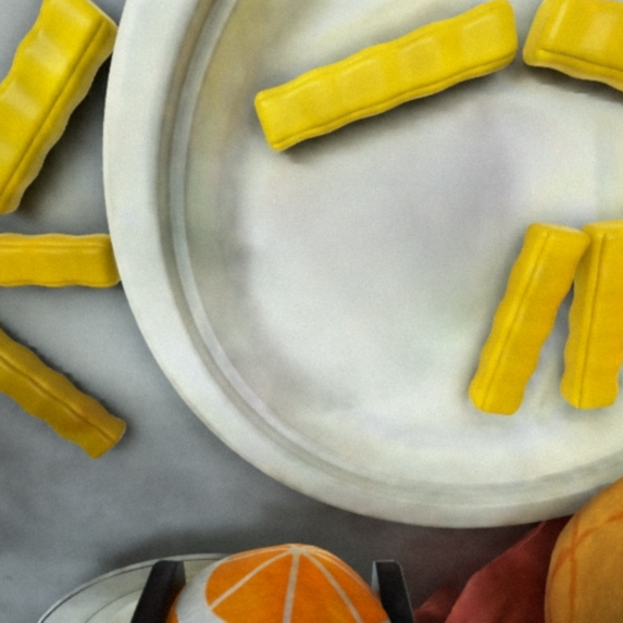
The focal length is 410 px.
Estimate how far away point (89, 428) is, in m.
0.12
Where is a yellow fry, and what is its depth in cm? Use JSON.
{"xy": [333, 85], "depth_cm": 8.3}
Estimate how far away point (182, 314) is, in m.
0.10
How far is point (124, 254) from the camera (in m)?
0.09
